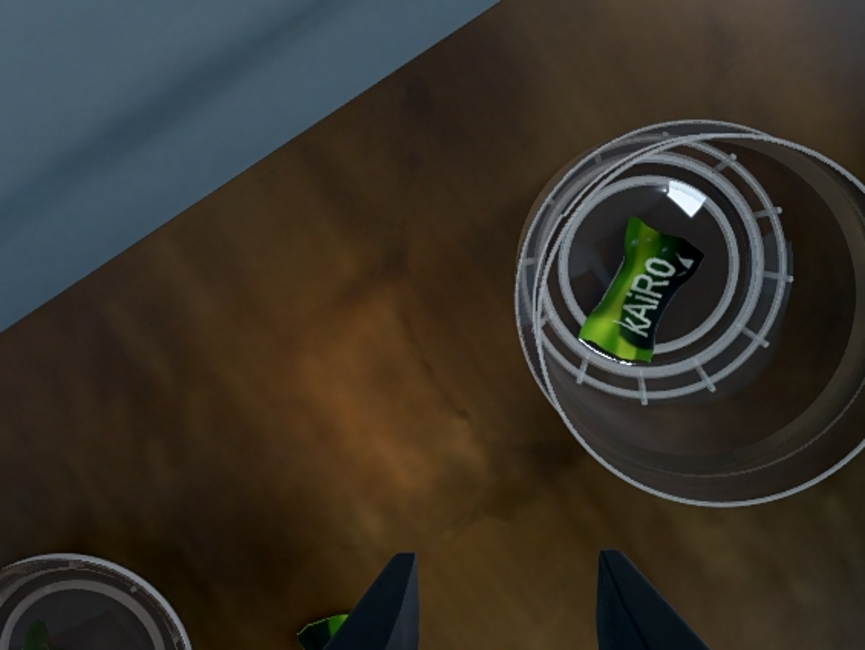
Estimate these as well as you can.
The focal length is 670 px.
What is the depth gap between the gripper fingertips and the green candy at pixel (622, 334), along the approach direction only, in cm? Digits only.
12.1

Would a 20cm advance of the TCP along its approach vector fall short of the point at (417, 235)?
No.

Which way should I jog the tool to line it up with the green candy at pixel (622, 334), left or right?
right

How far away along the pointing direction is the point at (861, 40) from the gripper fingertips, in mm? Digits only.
147

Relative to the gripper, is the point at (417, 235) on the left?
Yes.

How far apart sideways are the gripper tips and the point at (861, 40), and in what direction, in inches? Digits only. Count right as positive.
4.8

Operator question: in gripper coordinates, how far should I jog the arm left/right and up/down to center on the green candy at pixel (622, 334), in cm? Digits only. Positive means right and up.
4.1, -1.8

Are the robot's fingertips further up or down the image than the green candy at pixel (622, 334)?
Down.

